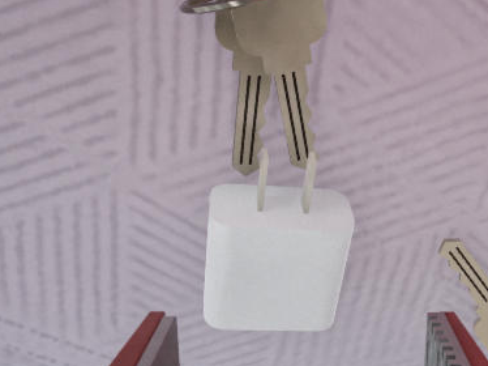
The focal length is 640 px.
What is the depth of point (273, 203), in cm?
17.8
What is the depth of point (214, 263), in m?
0.175
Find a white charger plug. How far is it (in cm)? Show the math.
Location: (286, 267)
Edge pixels: (207, 236), (349, 245)
Size in pixels = √((349 − 207)² + (245 − 236)²) = 142 px
Physical size ≈ 3.8 cm
Depth = focal length × physical size ÷ size in pixels = 640 × 3.8 ÷ 142 = 17.1 cm
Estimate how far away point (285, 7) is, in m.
0.152
